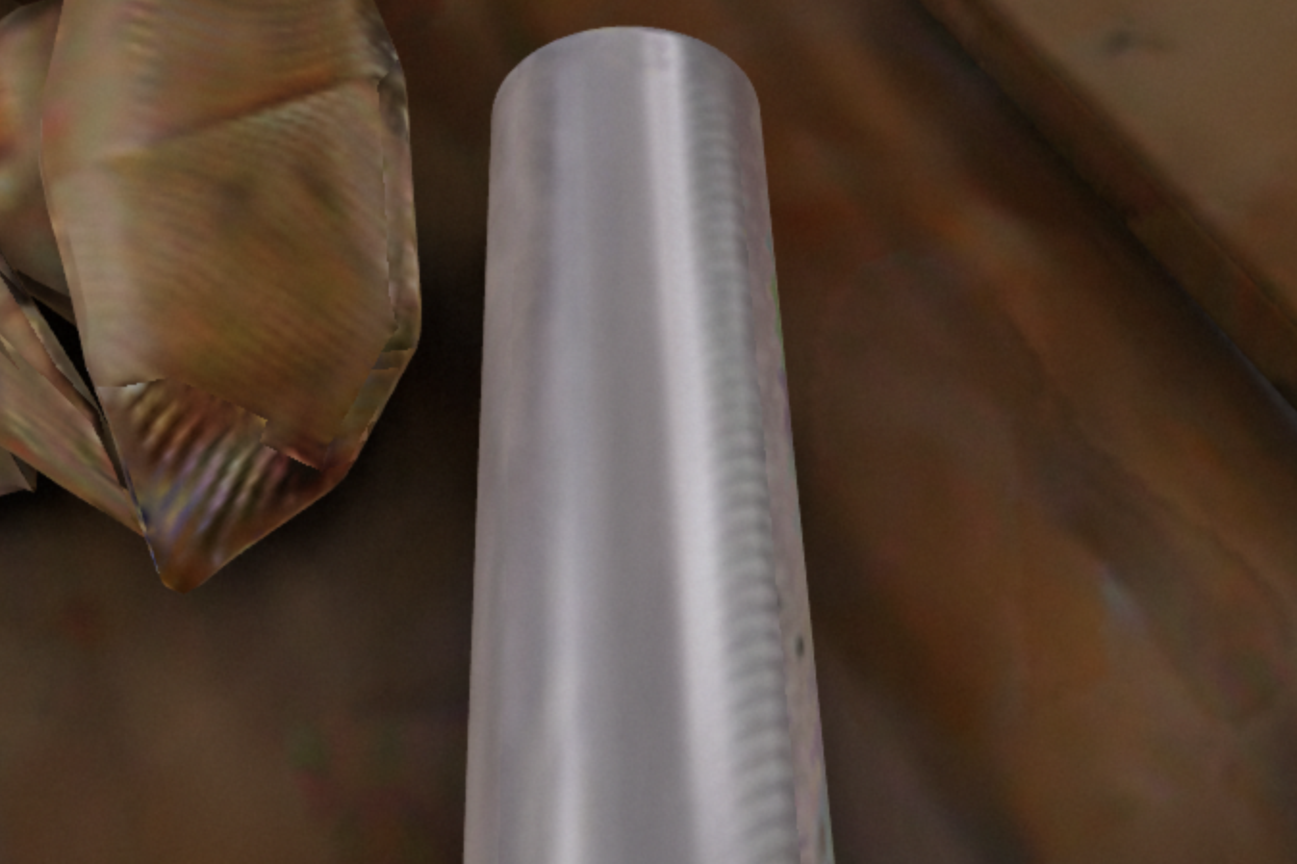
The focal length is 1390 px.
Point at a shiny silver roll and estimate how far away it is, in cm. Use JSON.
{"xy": [666, 749], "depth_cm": 14.2}
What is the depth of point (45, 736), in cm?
18.4
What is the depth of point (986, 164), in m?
0.236
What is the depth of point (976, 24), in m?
0.240
